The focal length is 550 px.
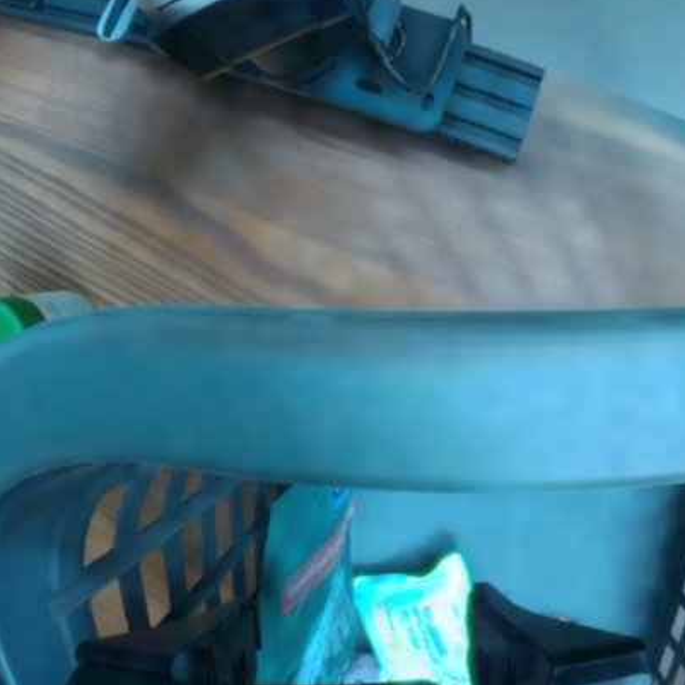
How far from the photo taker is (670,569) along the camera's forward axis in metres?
0.30

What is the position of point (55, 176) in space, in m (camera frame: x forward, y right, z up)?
(0.364, -0.222, 0.118)

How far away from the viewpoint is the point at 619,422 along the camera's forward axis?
51mm

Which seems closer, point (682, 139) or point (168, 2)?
point (168, 2)

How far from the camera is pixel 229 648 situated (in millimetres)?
123

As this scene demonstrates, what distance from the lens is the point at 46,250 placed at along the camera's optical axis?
1.232ft

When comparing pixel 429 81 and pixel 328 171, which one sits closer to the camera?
pixel 429 81

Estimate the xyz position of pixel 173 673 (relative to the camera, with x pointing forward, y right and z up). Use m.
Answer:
(0.092, -0.033, -0.067)

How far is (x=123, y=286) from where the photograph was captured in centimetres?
36.6

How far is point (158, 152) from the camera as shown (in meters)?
0.34

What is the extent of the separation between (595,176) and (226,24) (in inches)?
9.31

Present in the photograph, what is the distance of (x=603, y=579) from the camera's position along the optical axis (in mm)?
315

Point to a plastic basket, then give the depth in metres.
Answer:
(532, 434), 0.052 metres

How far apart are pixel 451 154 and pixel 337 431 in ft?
0.95

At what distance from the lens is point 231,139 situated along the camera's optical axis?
334 millimetres

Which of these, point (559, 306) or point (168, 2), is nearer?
point (168, 2)

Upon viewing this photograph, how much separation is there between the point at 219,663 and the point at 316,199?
0.27 m

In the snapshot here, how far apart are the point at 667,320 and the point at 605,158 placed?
296 mm
